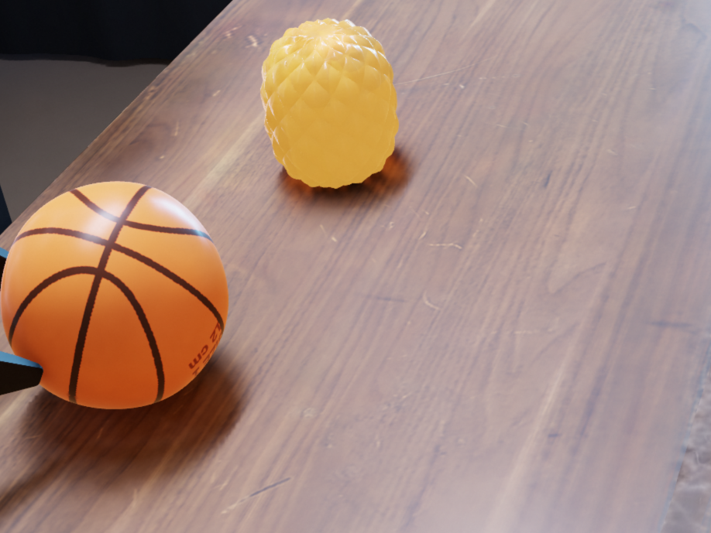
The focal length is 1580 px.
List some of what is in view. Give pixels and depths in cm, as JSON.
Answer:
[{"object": "yellow toy fruit", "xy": [324, 139], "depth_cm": 96.5}, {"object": "orange basketball", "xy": [133, 263], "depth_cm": 77.1}]

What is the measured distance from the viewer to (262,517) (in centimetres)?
75.0

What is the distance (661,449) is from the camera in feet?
2.455

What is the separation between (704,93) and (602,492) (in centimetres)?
38.3

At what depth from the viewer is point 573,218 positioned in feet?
3.039

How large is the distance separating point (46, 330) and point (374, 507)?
183 mm

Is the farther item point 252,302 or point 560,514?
point 252,302

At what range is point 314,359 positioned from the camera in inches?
33.43

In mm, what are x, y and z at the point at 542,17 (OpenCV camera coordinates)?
(137, -182, 1159)

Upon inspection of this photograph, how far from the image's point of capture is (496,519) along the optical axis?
0.725m

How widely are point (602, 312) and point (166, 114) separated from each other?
1.336 feet

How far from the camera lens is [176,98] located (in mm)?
1142

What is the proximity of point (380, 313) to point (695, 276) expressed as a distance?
0.171m

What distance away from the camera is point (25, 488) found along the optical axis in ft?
2.607

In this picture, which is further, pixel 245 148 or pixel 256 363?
pixel 245 148

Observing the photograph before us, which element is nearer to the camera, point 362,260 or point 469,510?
point 469,510

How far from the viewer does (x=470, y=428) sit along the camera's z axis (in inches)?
30.76

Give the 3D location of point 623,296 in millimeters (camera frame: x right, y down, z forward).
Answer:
(143, 16, 854)
